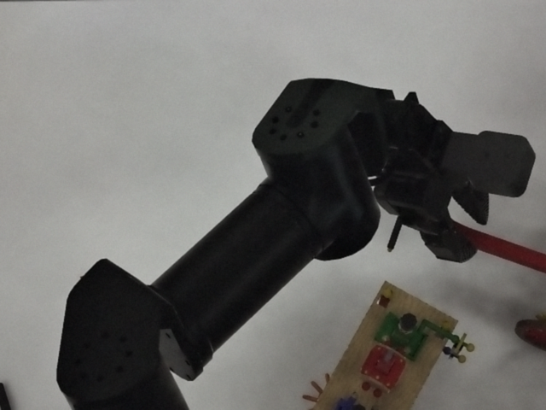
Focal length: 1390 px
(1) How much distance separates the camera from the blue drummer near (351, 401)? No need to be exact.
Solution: Roughly 1.3 m
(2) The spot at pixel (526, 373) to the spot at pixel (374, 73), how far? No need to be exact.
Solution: Roughly 0.4 m
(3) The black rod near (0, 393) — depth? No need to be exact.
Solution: Roughly 1.4 m
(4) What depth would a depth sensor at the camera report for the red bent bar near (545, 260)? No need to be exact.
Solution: Roughly 1.4 m
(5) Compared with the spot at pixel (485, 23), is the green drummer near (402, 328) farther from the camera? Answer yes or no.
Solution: No
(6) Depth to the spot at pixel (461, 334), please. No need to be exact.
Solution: Roughly 1.5 m
